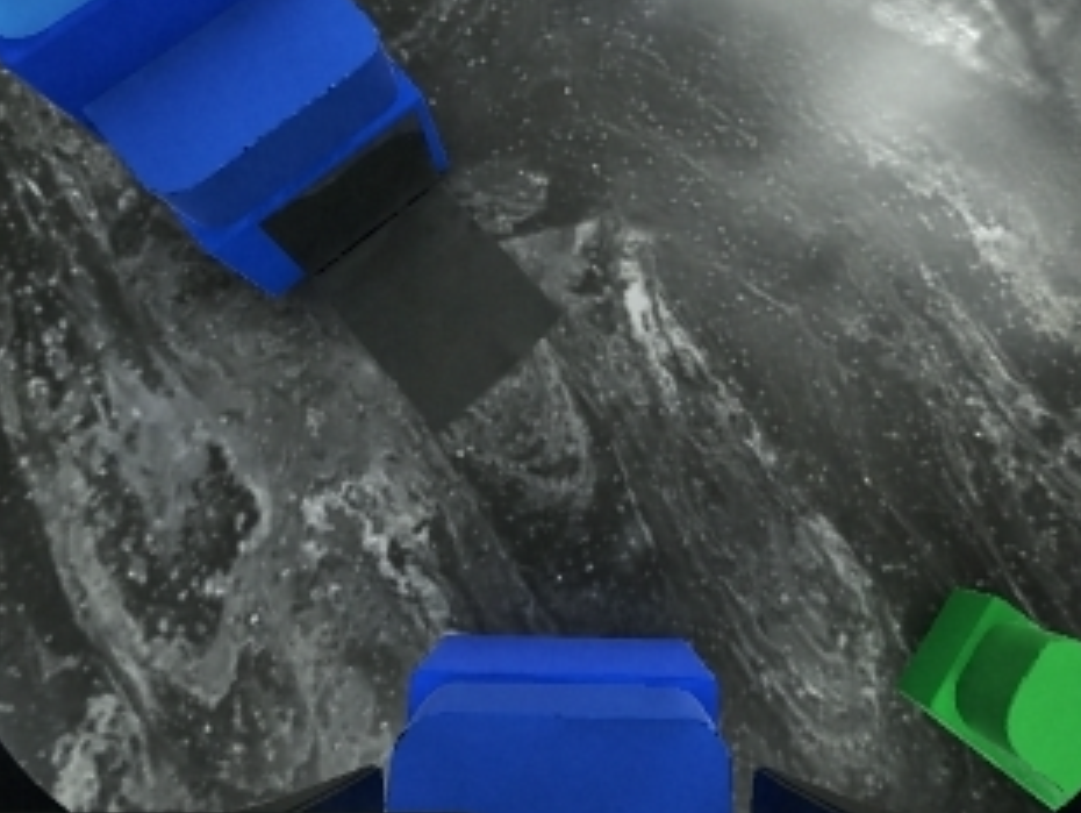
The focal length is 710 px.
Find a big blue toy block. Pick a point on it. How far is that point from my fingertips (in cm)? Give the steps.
Where the fingertips would meet: pixel (569, 785), depth ≈ 14.0 cm
Big blue toy block: pixel (263, 123), depth ≈ 14.9 cm
Ahead = object depth - fingertip depth = 14.9 - 14.0 = 0.9 cm
Right of the fingertips ≈ -6.5 cm
Down from the fingertips ≈ -13.4 cm
Straight-line distance = sqrt(ahead^2 + right^2 + down^2) = sqrt(0.9^2 + (-6.5)^2 + (-13.4)^2) = 14.9 cm
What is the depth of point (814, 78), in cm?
22.0
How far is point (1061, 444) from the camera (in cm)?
19.6
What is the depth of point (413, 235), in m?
0.20
